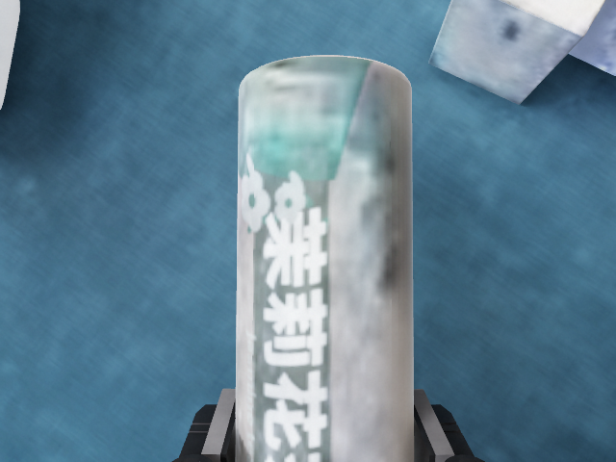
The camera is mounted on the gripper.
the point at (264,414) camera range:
0.14 meters
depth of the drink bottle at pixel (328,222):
0.14 meters
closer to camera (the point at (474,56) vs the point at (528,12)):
The point at (528,12)
